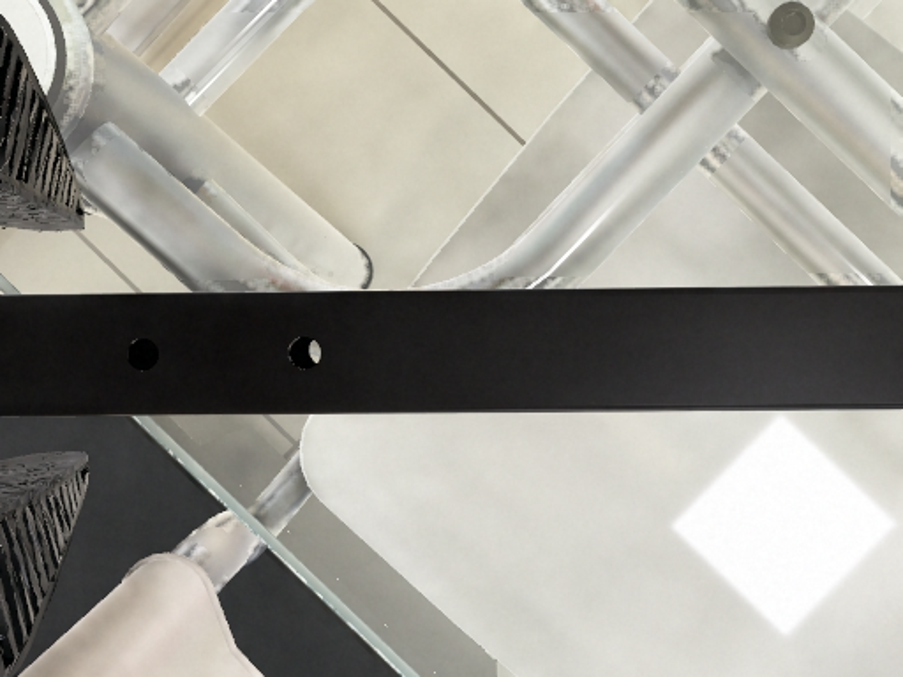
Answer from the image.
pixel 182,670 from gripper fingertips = 14.1 centimetres
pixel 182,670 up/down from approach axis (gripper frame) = down: 10.1 centimetres
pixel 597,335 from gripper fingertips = 10.6 centimetres
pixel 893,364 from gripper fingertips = 16.5 centimetres
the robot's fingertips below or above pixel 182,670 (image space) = above
